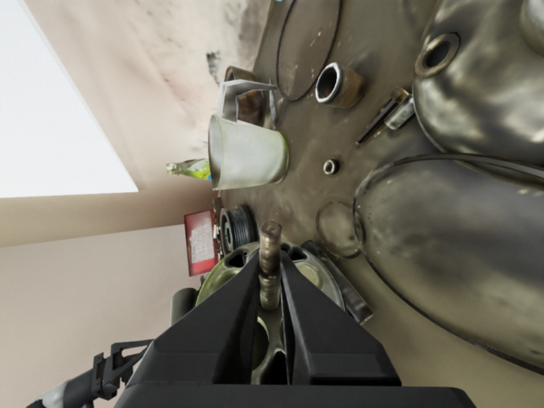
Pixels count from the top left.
From the viewpoint of this photo, the brown metal socket at column 343, row 84 is 10.8 centimeters away.
In camera coordinates, the thin dark ring at column 349, row 256 has a depth of 14.1 centimeters.
Of the yellow green bottle at column 197, row 170 and the surface at column 177, row 318, the camera is closer to the surface at column 177, row 318.
From the lens, the dark bolt at column 394, row 101 is about 9.8 centimeters away.
Looking through the camera, the white measuring jug at column 237, row 149 is about 17.1 centimeters away.
